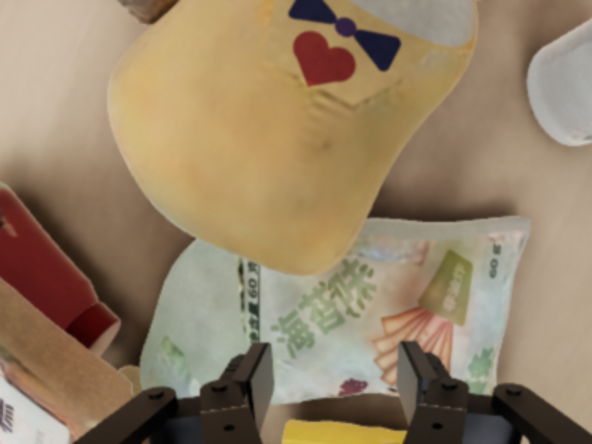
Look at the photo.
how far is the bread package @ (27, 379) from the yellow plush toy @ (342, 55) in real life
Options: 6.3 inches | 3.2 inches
6.3 inches
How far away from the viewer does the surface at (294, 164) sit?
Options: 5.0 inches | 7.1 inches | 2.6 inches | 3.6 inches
5.0 inches
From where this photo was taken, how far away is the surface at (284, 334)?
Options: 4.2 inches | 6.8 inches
6.8 inches
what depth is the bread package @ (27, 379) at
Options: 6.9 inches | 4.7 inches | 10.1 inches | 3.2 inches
4.7 inches
